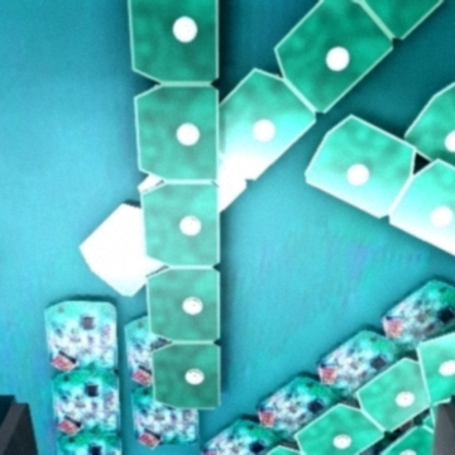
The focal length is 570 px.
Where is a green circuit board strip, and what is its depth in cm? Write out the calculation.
Position in the image: (175, 151)
Endpoints: (141, 204), (219, 204)
Size in the image = 219 - 141 = 78 px
Physical size ≈ 2.4 cm
Distance = focal length * physical size / size in the image = 570 * 2.4 / 78 = 17.5 cm
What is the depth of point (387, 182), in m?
0.173
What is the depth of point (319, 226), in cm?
18.6
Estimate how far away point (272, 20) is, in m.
0.161
